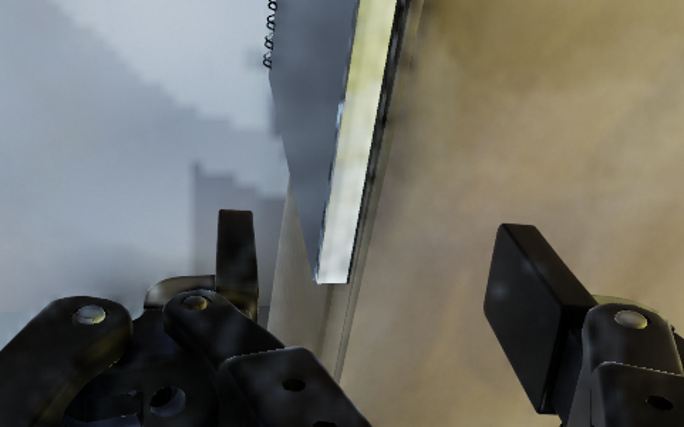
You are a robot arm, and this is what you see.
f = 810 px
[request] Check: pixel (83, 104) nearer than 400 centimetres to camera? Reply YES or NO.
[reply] YES
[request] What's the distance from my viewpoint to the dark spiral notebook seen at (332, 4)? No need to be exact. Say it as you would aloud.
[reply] Twenty-two centimetres
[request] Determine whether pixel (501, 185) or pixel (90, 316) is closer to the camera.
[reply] Pixel (90, 316)
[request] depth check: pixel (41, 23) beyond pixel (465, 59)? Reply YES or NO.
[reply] YES
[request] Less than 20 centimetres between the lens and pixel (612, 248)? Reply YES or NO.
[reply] NO
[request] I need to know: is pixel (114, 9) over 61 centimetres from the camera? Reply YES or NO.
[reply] YES
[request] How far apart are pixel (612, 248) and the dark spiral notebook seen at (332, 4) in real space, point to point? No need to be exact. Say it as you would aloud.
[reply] Thirteen centimetres
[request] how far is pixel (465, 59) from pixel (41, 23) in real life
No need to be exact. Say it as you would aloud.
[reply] One hundred thirty-seven centimetres
